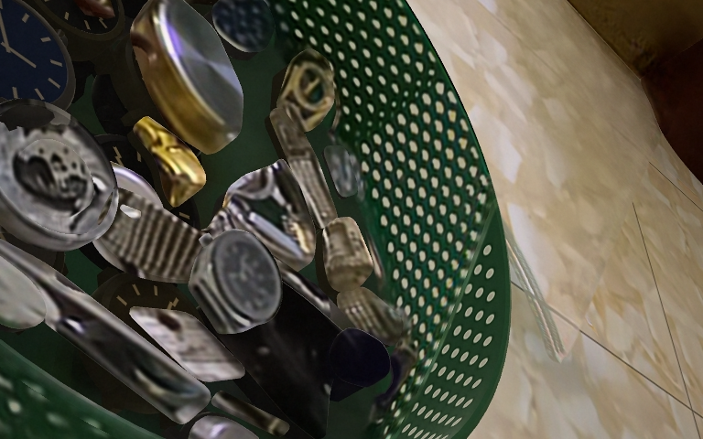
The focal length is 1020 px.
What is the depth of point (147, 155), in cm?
26.5
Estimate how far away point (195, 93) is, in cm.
26.9
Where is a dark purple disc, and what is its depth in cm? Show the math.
Position in the image: (363, 356)
Opposite edges: (338, 333), (364, 387)
Apparent size = √((364 − 338)² + (387 − 333)²) = 60 px
Physical size ≈ 1.6 cm
Depth = focal length × physical size ÷ apparent size = 1020 × 1.6 ÷ 60 = 27.2 cm
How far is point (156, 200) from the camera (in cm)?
25.6
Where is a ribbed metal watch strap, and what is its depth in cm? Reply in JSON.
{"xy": [161, 246], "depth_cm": 24.7}
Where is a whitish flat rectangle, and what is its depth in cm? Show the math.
Position in the image: (205, 366)
Opposite edges: (154, 308), (227, 379)
Apparent size = √((227 − 154)² + (379 − 308)²) = 102 px
Physical size ≈ 2.5 cm
Depth = focal length × physical size ÷ apparent size = 1020 × 2.5 ÷ 102 = 25.0 cm
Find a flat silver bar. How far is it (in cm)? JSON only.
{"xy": [146, 371], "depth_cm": 22.5}
